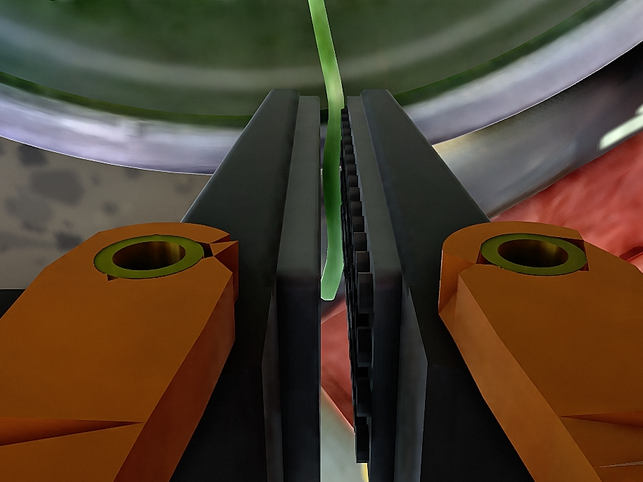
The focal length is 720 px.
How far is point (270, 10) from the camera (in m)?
0.14
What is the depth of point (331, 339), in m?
0.17
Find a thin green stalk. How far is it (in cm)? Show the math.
Position in the image: (333, 181)
Endpoints: (324, 2), (336, 291)
Span in pixels = sqrt((336 - 324)^2 + (291 - 2)^2) = 289 px
Actual span: about 4.4 cm
Distance from the camera = focal length * actual span / span in pixels = 720 * 4.4 / 289 = 11.0 cm
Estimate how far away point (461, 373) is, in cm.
3.9
